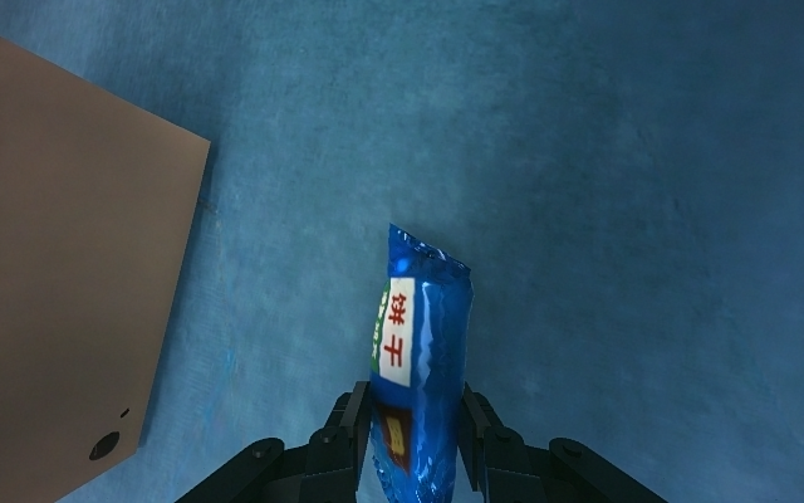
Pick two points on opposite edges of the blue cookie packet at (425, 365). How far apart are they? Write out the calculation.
Real size ~ 4.2 cm
Edge pixels: (370, 360), (464, 370)
Apparent size = sqrt((464 - 370)**2 + (370 - 360)**2) = 95 px
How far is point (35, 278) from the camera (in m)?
0.120
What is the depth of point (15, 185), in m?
0.109
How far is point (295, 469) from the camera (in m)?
0.078
